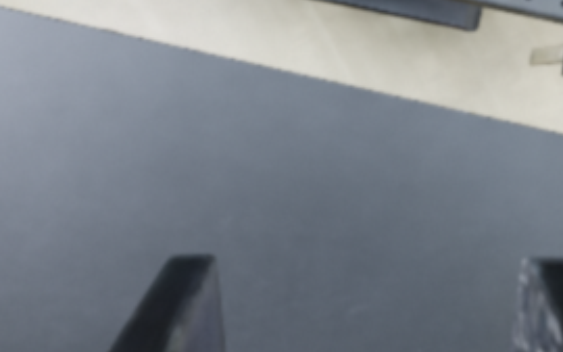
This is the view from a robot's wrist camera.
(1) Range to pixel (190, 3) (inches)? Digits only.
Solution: 48
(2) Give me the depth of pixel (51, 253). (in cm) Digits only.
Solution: 53
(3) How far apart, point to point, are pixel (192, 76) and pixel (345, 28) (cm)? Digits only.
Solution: 77
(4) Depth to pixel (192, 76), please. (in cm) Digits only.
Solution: 49
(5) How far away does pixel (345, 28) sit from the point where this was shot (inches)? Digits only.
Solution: 47
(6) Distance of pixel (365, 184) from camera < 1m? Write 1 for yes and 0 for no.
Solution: 1
